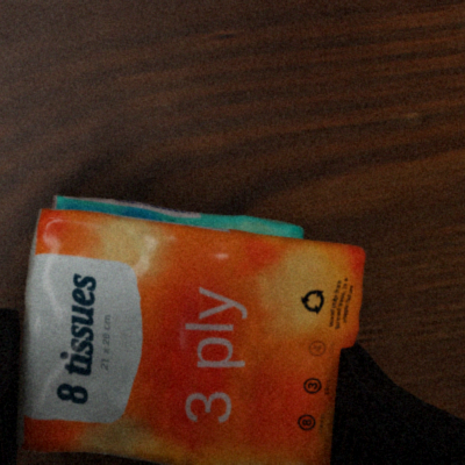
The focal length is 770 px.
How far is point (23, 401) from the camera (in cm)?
15.7
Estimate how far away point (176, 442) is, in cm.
16.3
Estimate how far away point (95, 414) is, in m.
0.158
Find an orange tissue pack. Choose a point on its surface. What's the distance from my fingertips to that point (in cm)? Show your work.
Where the fingertips would meet: pixel (174, 358), depth: about 17.4 cm
Orange tissue pack: pixel (121, 362), depth: about 15.9 cm
Ahead = object depth - fingertip depth = 15.9 - 17.4 = -1.5 cm
Right of the fingertips: about -1.2 cm
Down from the fingertips: about -0.2 cm
Total distance = sqrt(ahead^2 + right^2 + down^2) = sqrt((-1.5)^2 + (-1.2)^2 + (-0.2)^2) = 1.9 cm
